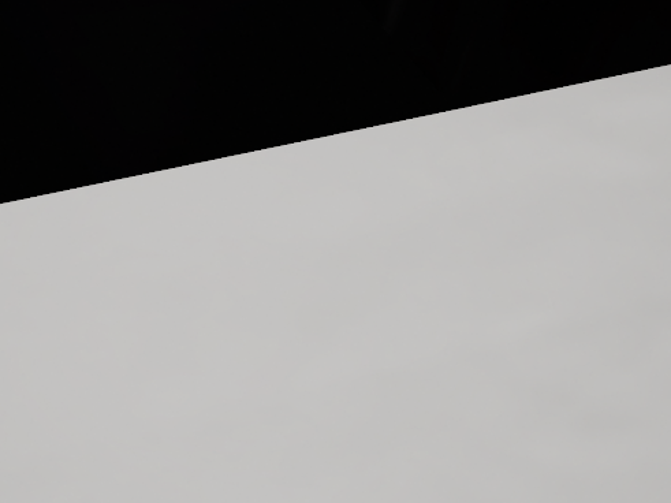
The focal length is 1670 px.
For the surface at 373,129 and the surface at 94,33, which is farther from the camera?
Looks like the surface at 94,33.
For this image, determine the depth of the surface at 596,218.
About 19 inches.
Am I right that the surface at 3,432 is closer to the camera than the surface at 591,28, or not?
Yes.
distance camera the surface at 346,234
The surface at 346,234 sits about 18 inches away.
